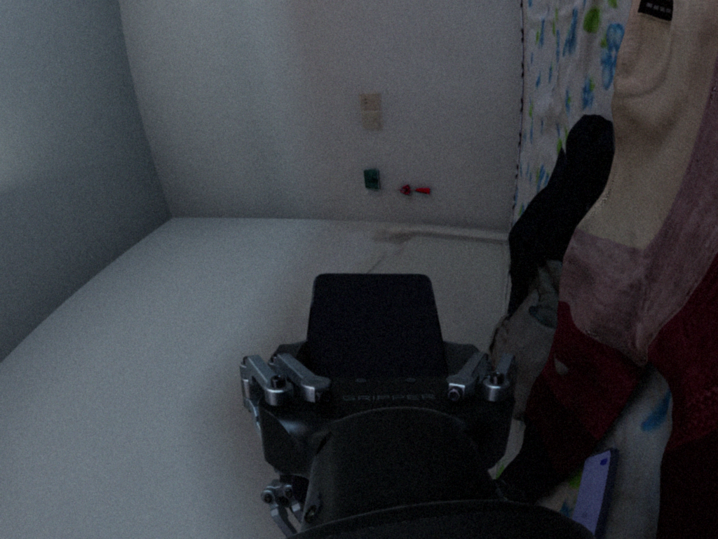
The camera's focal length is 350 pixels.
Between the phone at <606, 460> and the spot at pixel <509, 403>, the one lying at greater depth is the phone at <606, 460>.
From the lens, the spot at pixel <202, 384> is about 970 mm away.
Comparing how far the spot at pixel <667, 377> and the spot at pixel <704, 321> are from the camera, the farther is the spot at pixel <667, 377>.
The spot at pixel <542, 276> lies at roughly 495 mm from the camera.
